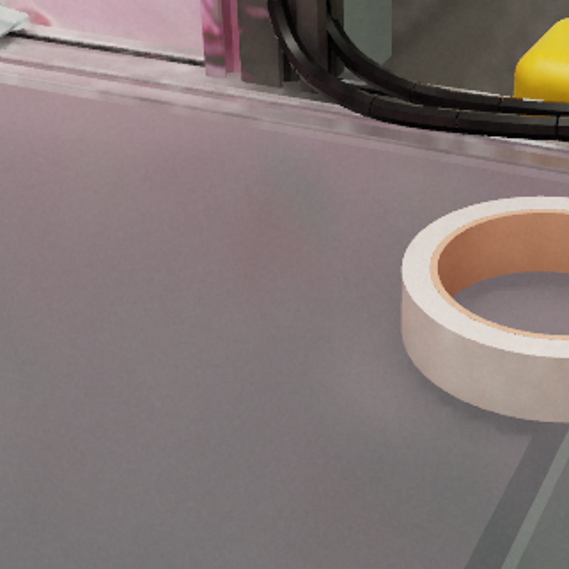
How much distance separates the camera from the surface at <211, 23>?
Somewhere near 0.652 metres.
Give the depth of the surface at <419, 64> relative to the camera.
The camera is 0.688 metres from the surface at <419, 64>.
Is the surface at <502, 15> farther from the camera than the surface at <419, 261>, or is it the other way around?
The surface at <502, 15> lies farther out.
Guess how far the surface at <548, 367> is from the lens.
0.422 metres.
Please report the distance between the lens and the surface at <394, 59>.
The surface at <394, 59> sits about 0.694 metres away.
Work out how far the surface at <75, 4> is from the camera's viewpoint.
Estimated at 0.716 metres.
